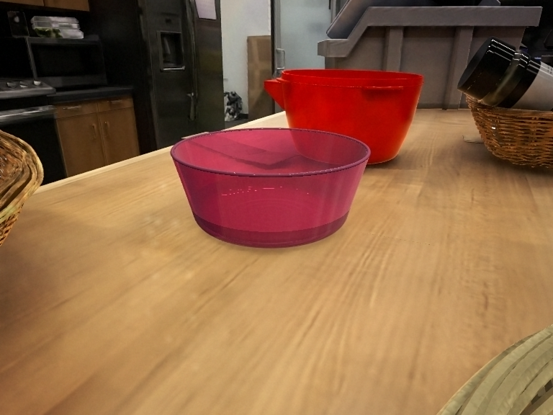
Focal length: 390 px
the brown oval basket located at (533, 154) z distance from camera - 13.5 in.
pixel (468, 222) z distance from camera - 9.9 in.
pixel (320, 328) z distance from camera - 6.1 in.
pixel (447, 349) z distance from camera - 5.7 in.
